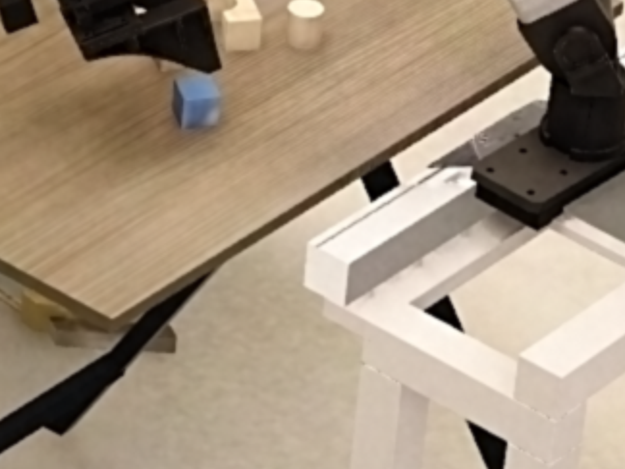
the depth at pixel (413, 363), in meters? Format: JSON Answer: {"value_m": 3.27}
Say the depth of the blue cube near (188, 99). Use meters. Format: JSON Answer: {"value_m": 3.38}
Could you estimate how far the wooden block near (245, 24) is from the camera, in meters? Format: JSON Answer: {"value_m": 3.48}
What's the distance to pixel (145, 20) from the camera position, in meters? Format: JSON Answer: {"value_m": 3.28}
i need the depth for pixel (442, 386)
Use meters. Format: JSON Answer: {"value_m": 3.26}
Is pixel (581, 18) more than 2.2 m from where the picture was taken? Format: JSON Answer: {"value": true}
